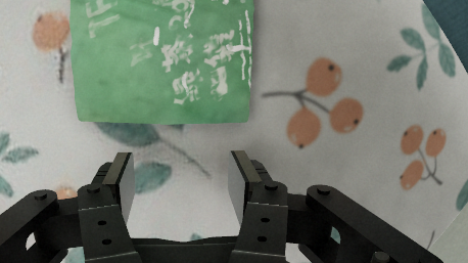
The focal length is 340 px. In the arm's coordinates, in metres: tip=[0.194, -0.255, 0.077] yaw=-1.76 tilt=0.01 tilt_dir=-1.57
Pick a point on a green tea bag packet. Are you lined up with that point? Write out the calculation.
Green tea bag packet: at (156, 20)
Where the gripper would land: (180, 152)
Error right in the image ≈ -0.010 m
Error up in the image ≈ 0.070 m
Image right, in the arm's axes = (cos(yaw), sin(yaw)) = (cos(-1.76), sin(-1.76)) = (-0.188, -0.982)
Image up, in the arm's axes = (-sin(yaw), cos(yaw)) = (0.982, -0.188)
Move = error right × image right + error up × image up = -0.010 × (-0.188, -0.982) + 0.070 × (0.982, -0.188) = (0.071, -0.003) m
Target = tip + move = (0.194, -0.255) + (0.071, -0.003) = (0.265, -0.258) m
Distance to move = √(0.071² + (-0.003)²) = 0.071 m
Lined up (within 0.02 m)? 0.071 ≥ 0.02, so no
